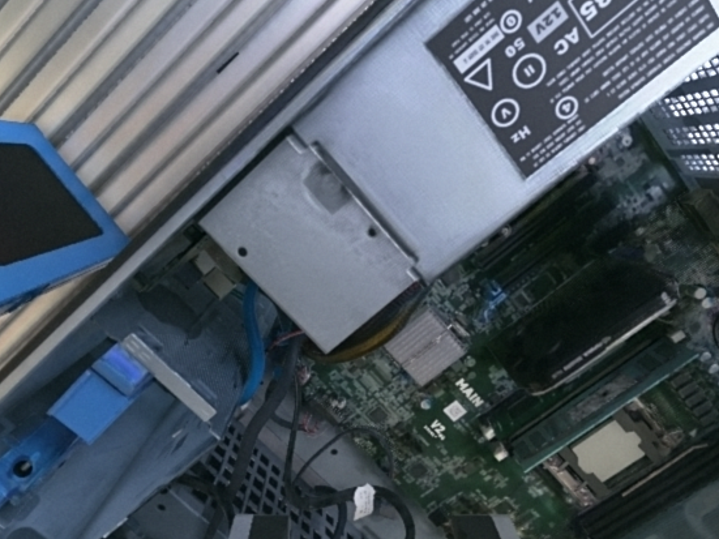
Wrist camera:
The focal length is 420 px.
how far is the hand from the black cable at pixel x=304, y=504 at the finger tips -> 10.3 cm.
How far is the memory module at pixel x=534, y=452 laterally from where the fingertips are? -> Right 12.7 cm.
Is the tool tip left of the point at x=683, y=376? Reply YES or NO. -> YES.
